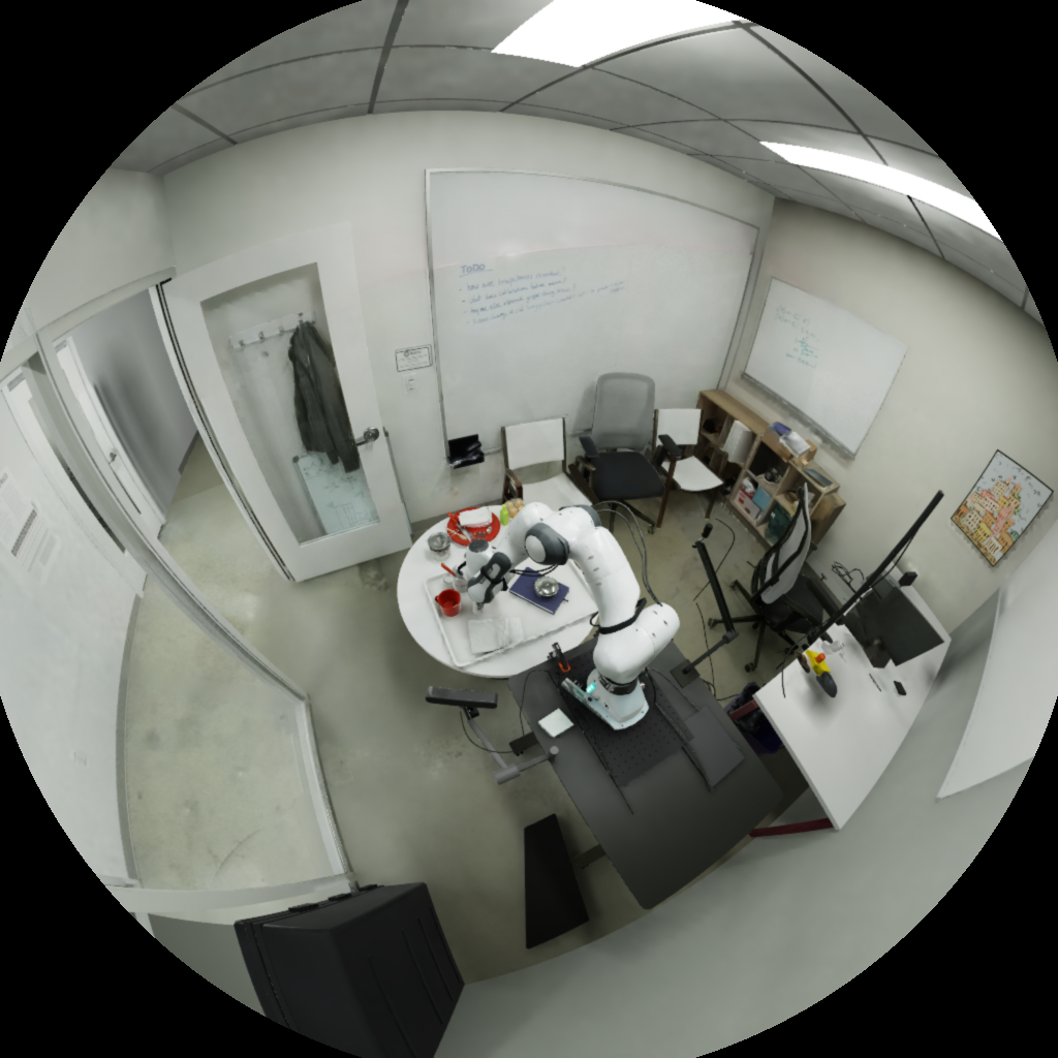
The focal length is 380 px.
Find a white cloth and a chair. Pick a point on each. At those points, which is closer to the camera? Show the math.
White cloth: pixel (483, 641), depth ≈ 140.9 cm
Chair: pixel (558, 490), depth ≈ 260.6 cm
Compare the depths: 140.9 < 260.6
Answer: white cloth
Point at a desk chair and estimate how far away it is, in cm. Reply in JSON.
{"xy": [783, 587], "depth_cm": 173.7}
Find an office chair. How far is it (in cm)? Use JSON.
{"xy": [621, 409], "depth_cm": 252.2}
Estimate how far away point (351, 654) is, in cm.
208.5
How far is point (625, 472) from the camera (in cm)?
260.2
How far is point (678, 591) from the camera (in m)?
2.51
